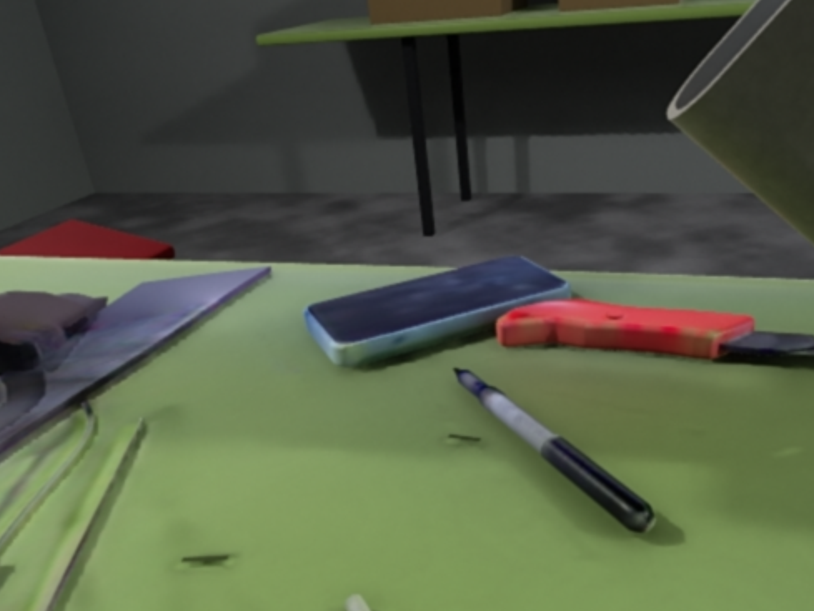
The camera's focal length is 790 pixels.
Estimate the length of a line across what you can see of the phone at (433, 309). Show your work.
Actual size ≈ 15.4 cm
Endpoints: (316, 339), (562, 278)
Size in the image = √((562 − 316)² + (339 − 278)²) = 253 px
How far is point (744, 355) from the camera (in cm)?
40.8
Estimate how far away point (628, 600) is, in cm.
26.3
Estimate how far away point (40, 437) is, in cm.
39.3
